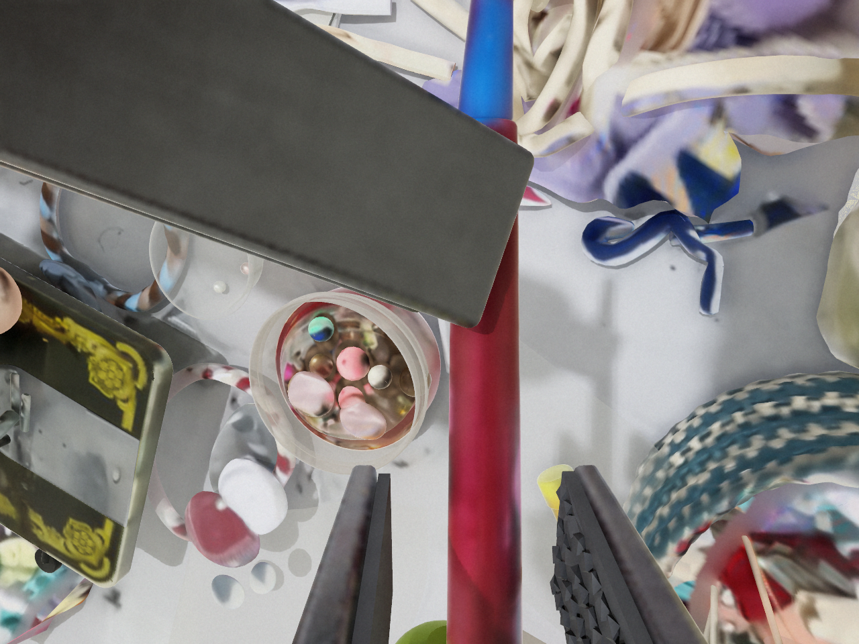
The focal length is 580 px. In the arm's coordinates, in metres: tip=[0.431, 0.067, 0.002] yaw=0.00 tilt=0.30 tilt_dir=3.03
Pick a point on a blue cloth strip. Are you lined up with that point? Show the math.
Blue cloth strip: at (629, 251)
Where the gripper would land: (480, 512)
Gap right in the image ~ 0.029 m
Gap up in the image ~ 0.023 m
Image right, in the arm's axes = (cos(yaw), sin(yaw)) = (cos(0.00), sin(0.00)) = (1.000, 0.000)
Image up, in the arm's axes = (-sin(yaw), cos(yaw)) = (0.000, 1.000)
Move = gap right * image right + gap up * image up = 0.029 * (1.000, 0.000) + 0.023 * (0.000, 1.000) = (0.029, 0.023) m
New position = tip + move = (0.431, 0.067) + (0.029, 0.023) = (0.460, 0.090) m
Distance to move = sqrt(0.029**2 + 0.023**2) = 0.037 m
Lined up (within 0.02 m)? 0.037 >= 0.02, so no
